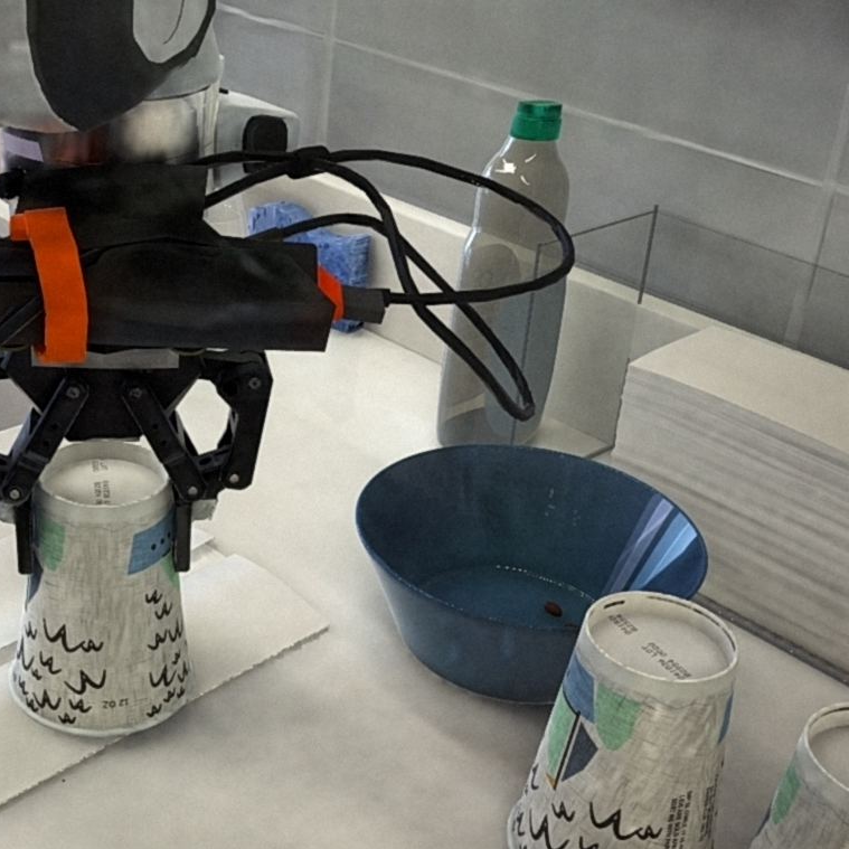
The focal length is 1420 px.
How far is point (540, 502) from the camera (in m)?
0.79
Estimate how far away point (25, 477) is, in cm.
60.3
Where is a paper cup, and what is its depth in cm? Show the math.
Position in the image: (676, 695)
Edges: (549, 721), (725, 743)
Size in pixels = sqrt((725 - 549)^2 + (743 - 721)^2) = 177 px
Physical size: about 6.8 cm
Depth = focal length * physical size / size in pixels = 1420 * 6.8 / 177 = 54.6 cm
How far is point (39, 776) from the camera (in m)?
0.62
